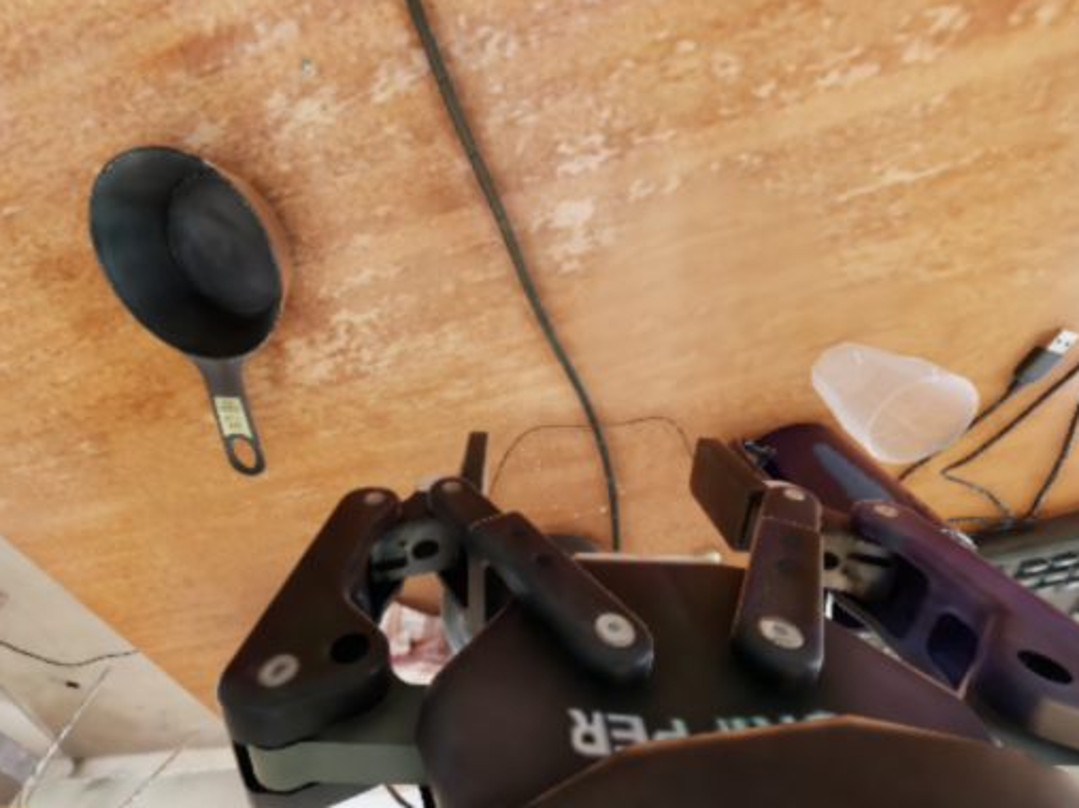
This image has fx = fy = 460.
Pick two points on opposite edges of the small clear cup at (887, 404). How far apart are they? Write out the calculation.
Real size ≈ 5.0 cm
Endpoints: (867, 450), (908, 357)
Size in the image = √((908 - 867)² + (450 - 357)²) = 102 px
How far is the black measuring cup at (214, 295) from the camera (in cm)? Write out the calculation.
Real size ≈ 7.9 cm
Endpoints: (155, 336), (288, 246)
Size in the image = √((288 - 155)² + (336 - 246)²) = 161 px
Depth = focal length · real size / size in the image = 460 · 7.9 / 161 = 22.6 cm
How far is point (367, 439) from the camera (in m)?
0.30
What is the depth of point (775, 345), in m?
0.27
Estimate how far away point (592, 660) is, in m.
0.07
